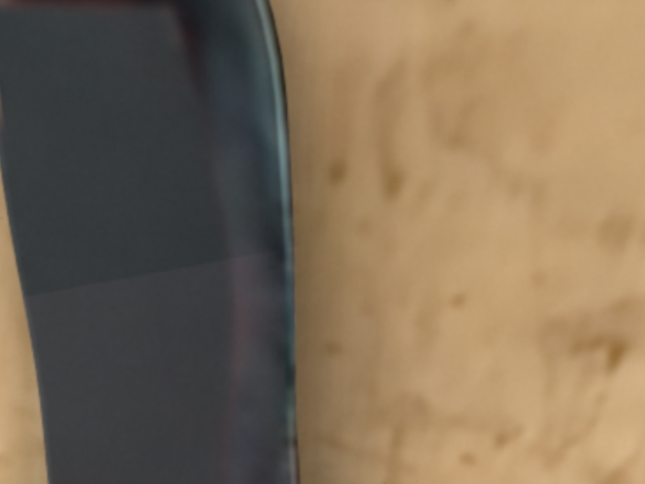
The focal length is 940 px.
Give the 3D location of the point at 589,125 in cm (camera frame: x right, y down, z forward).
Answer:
(3.4, -1.5, 13.0)

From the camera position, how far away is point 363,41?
12.0 centimetres

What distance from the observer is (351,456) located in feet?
0.50

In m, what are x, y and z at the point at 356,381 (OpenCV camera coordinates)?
(0.005, 0.021, 0.146)

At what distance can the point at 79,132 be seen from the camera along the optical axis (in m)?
0.10

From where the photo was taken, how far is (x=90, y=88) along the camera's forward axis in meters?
0.10

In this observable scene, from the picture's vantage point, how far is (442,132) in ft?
0.42

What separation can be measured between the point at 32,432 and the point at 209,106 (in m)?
0.07

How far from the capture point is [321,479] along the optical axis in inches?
6.08

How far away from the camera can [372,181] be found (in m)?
0.13

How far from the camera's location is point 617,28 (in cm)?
12.4

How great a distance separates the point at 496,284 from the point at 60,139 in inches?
2.69

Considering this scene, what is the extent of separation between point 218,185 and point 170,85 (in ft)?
0.04

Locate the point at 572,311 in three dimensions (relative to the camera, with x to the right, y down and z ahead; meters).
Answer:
(0.036, 0.010, 0.144)

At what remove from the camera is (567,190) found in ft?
0.44
